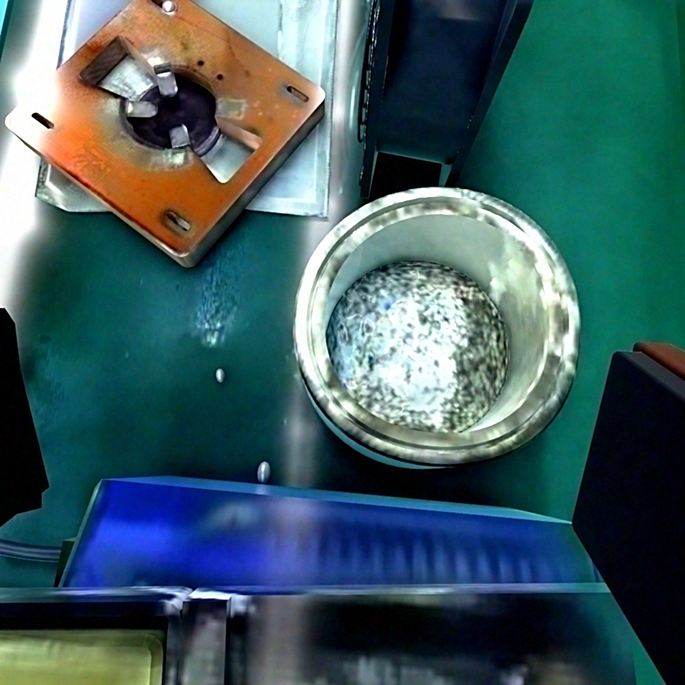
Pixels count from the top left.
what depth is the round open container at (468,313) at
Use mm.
235 mm

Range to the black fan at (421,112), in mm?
186 mm

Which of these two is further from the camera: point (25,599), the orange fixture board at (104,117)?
The orange fixture board at (104,117)

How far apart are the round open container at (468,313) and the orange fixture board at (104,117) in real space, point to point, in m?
0.186 m

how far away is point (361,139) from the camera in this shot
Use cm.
23.4 cm

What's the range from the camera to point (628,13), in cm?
28.2 cm

